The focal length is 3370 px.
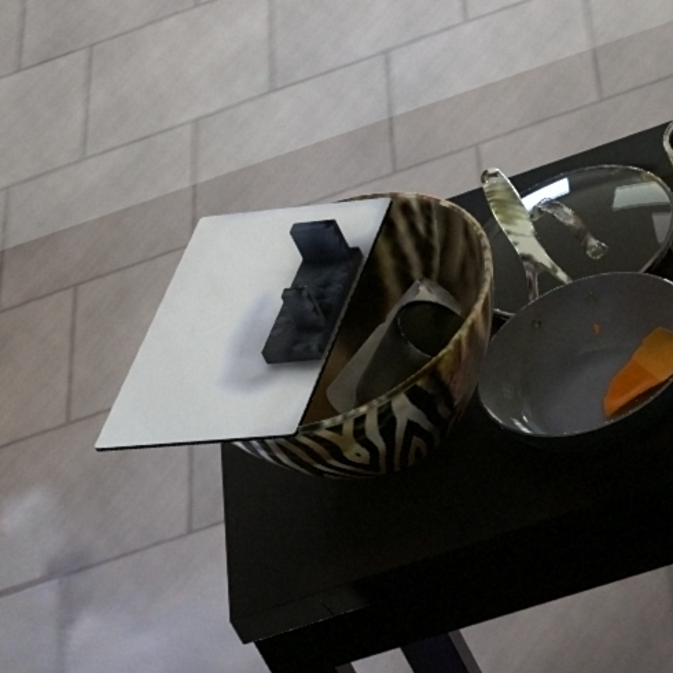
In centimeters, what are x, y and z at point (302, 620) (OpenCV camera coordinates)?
(-3.0, 25.0, 297.1)

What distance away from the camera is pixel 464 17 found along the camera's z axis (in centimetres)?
491.0

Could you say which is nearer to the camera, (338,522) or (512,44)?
(338,522)

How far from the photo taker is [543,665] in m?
3.86

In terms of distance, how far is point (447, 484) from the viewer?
2992 millimetres

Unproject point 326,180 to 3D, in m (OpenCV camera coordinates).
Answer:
(-0.014, -0.219, 4.740)

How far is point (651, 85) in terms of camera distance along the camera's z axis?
15.116ft

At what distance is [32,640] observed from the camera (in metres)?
4.25

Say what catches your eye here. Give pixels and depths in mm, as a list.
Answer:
- flat panel (247, 291): 3029 mm
- grey frying pan (544, 370): 3047 mm

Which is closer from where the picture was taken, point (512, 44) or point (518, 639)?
point (518, 639)

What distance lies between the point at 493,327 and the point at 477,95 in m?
1.66

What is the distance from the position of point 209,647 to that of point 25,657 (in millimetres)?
265

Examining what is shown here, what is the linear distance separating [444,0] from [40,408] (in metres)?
0.89

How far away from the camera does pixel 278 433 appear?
2863 millimetres

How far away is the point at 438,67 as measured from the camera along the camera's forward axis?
4839mm

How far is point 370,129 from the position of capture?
4.79 m

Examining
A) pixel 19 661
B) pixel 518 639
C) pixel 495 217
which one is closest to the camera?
pixel 495 217

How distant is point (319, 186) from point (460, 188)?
9.30 inches
